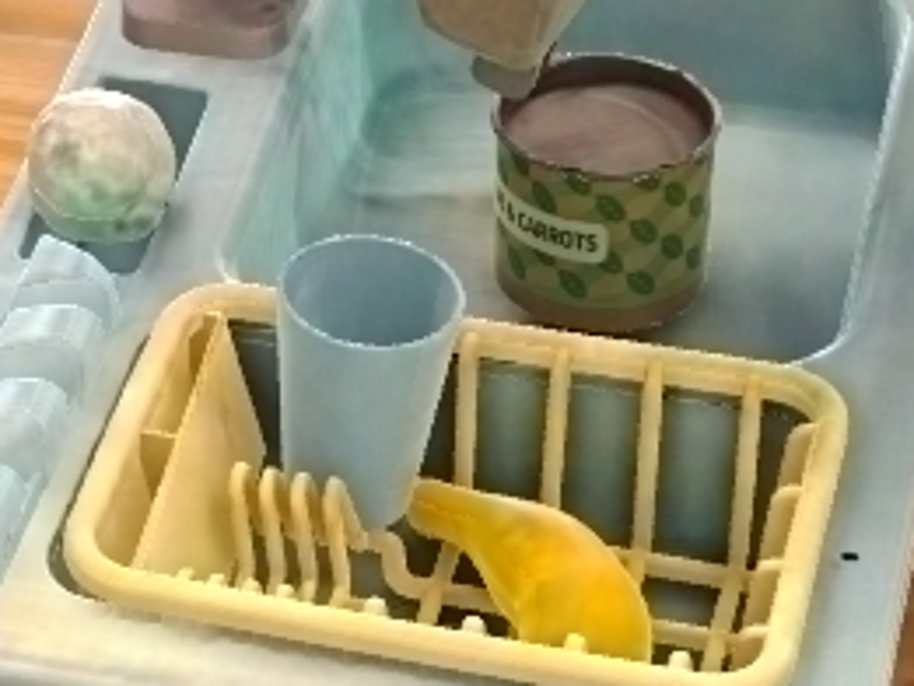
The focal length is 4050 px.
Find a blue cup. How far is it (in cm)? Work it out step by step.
Position in the image: (348, 421)
Opposite edges: (280, 358), (437, 400)
Span in pixels = sqrt((437 - 280)^2 + (400 - 358)^2) = 163 px
True span ≈ 4.2 cm
Depth = focal length * true span / span in pixels = 4050 * 4.2 / 163 = 104.4 cm
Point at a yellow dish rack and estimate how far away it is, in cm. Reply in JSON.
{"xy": [148, 460], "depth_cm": 106.3}
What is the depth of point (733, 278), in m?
1.20
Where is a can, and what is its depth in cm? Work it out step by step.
Position in the image: (551, 232)
Opposite edges: (493, 234), (710, 241)
Span in pixels = sqrt((710 - 493)^2 + (241 - 234)^2) = 217 px
True span ≈ 6.3 cm
Depth = focal length * true span / span in pixels = 4050 * 6.3 / 217 = 117.6 cm
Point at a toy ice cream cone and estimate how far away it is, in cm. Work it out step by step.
Position in the image: (85, 194)
Opposite edges: (99, 91), (99, 241)
Span in pixels = 241 - 91 = 150 px
True span ≈ 4.4 cm
Depth = focal length * true span / span in pixels = 4050 * 4.4 / 150 = 118.8 cm
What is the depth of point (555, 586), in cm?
103.1
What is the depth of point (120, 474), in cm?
104.5
